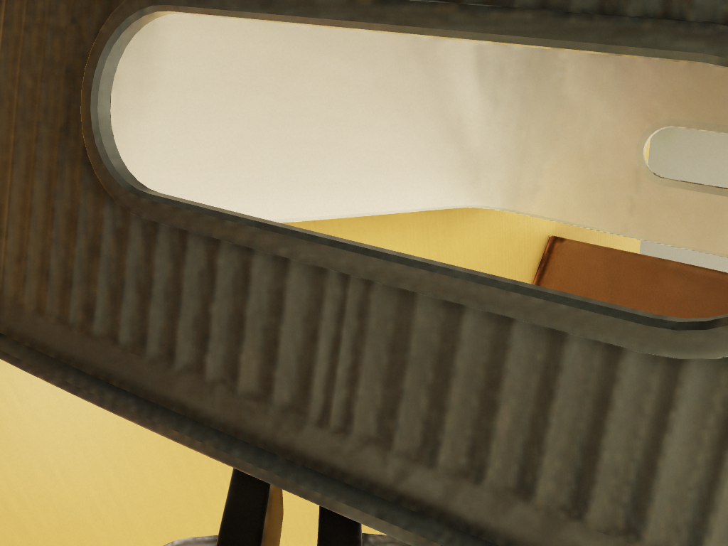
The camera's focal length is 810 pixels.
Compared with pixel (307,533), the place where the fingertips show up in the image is higher.
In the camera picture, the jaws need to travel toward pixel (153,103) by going up.
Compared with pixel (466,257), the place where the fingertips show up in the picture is lower.
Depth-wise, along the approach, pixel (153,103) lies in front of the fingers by 13 centimetres.
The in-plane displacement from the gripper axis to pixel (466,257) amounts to 8 centimetres to the right and 11 centimetres down.
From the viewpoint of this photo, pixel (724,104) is 42 centimetres away.
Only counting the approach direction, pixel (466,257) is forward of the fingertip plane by 34 centimetres.
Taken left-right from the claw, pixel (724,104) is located 20 centimetres to the right.
